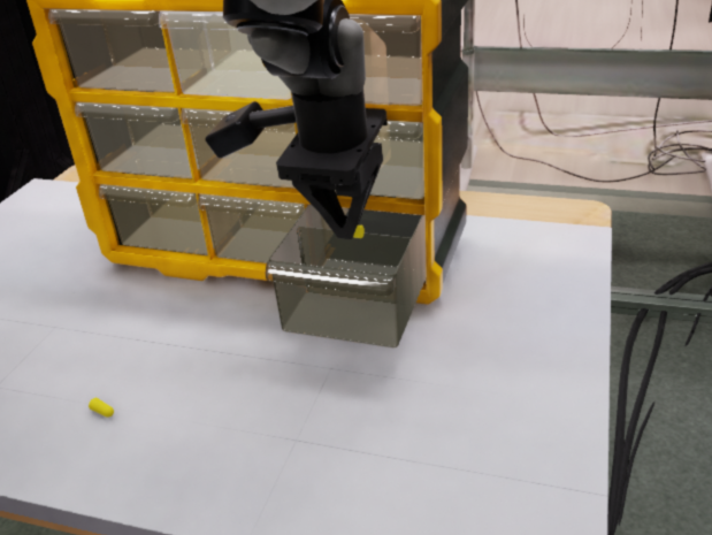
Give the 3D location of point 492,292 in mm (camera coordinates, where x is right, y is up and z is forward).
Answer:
(142, -26, 779)

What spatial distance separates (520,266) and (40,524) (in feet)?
1.721

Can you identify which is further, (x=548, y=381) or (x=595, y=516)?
(x=548, y=381)

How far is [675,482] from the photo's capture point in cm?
133.7

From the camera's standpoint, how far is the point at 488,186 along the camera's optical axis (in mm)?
2314

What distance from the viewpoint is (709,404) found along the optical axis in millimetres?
1489

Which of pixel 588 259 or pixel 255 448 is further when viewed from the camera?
pixel 588 259

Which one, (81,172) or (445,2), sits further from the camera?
(81,172)

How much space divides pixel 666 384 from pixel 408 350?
1.030m

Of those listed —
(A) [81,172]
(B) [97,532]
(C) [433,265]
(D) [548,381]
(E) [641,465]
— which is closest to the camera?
(B) [97,532]

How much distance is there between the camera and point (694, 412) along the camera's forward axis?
4.834 ft

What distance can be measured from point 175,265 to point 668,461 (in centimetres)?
101.2

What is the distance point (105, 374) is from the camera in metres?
0.711

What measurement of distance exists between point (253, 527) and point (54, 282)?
435 millimetres

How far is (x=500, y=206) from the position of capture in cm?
97.0

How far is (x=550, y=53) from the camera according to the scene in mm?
2120

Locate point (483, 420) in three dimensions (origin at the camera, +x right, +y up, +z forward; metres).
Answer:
(0.107, -0.128, 0.630)

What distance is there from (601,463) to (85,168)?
582mm

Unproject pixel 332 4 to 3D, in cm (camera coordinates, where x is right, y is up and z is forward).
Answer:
(-1.6, 18.1, 50.9)

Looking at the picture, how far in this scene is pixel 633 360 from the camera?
1.609 metres

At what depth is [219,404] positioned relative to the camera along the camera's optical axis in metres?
0.667

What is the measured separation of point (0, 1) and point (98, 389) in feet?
4.619

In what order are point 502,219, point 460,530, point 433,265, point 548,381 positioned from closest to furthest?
point 460,530, point 548,381, point 433,265, point 502,219
